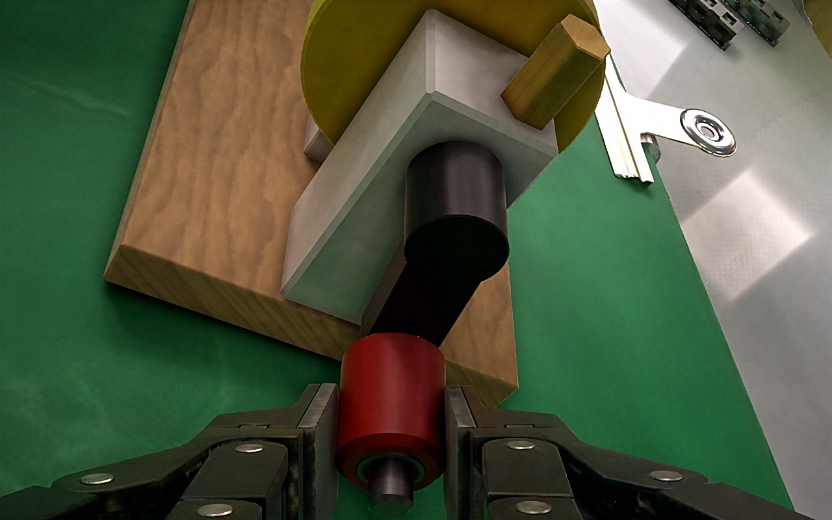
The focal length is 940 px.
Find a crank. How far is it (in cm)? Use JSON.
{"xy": [449, 180], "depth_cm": 15.9}
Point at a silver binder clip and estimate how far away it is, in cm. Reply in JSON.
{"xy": [623, 131], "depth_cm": 34.9}
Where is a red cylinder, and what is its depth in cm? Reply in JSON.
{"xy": [371, 420], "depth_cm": 16.1}
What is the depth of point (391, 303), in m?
0.17
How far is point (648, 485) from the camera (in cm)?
10.9
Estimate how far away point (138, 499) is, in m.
0.11
